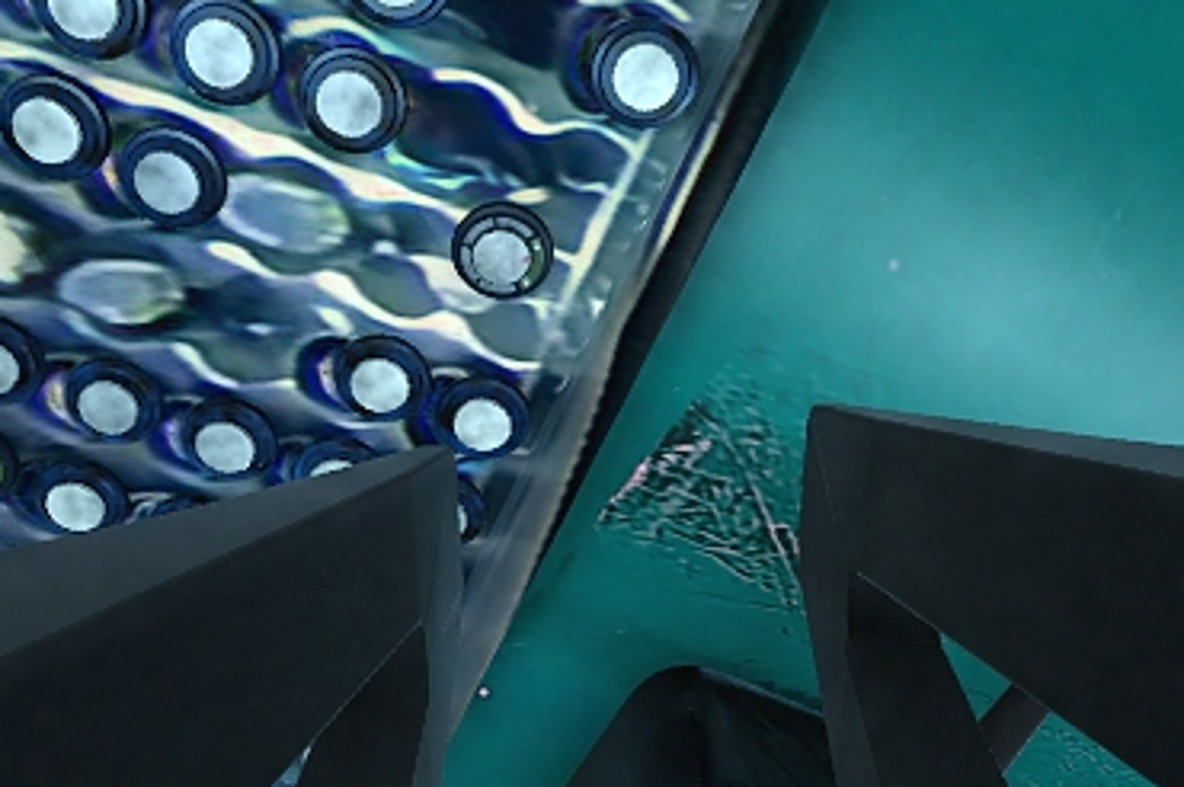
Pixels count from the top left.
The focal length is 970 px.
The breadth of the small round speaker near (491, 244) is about 1.6 centimetres.
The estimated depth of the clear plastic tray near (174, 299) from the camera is 15.6 centimetres.
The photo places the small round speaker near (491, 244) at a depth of 14.9 centimetres.
